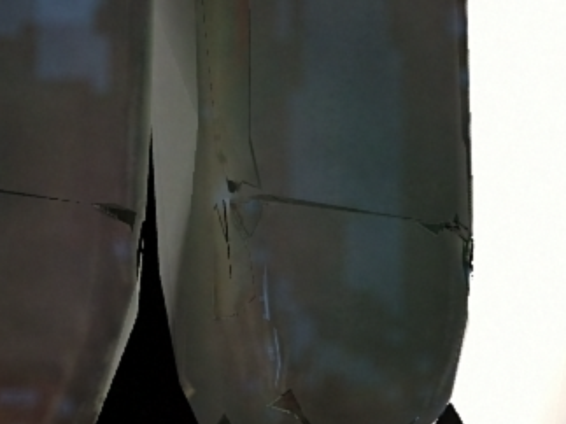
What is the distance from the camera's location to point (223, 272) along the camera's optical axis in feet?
0.23

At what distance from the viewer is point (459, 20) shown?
7.9cm

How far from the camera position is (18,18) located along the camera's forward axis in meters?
0.06

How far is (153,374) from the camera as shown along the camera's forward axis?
0.08m

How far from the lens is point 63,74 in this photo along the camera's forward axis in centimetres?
6.4

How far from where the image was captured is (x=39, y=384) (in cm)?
6.1

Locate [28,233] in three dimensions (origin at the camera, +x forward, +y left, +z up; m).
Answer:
(0.062, 0.010, -0.001)

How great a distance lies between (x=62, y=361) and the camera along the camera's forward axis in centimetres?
6.1

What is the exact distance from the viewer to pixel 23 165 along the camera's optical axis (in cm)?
6.2

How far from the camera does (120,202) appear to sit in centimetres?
6.4
